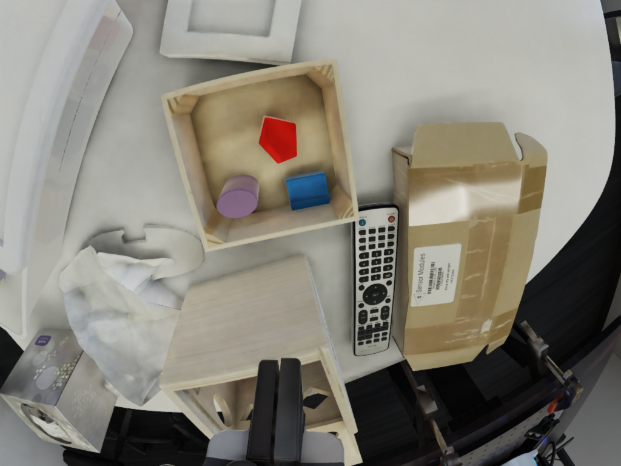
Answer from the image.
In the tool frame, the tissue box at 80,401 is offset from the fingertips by 27.3 cm to the left, 21.9 cm down and 5.8 cm forward.
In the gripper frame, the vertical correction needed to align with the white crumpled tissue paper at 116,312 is 14.7 cm down.
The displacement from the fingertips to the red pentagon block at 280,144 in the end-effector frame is 1.2 cm to the left, 3.8 cm up and 16.5 cm forward.
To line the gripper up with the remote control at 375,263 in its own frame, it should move 7.9 cm to the right and 9.8 cm down.
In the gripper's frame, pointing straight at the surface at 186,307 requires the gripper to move down.
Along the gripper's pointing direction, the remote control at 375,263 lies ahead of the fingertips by 19.6 cm.
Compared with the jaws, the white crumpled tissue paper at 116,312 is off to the left.
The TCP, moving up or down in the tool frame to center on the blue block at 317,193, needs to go 1.8 cm down.
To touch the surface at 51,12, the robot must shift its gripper 14.8 cm to the left, 15.8 cm up and 9.8 cm forward.
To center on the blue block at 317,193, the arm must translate right.
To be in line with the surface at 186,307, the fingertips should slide 11.6 cm to the left.
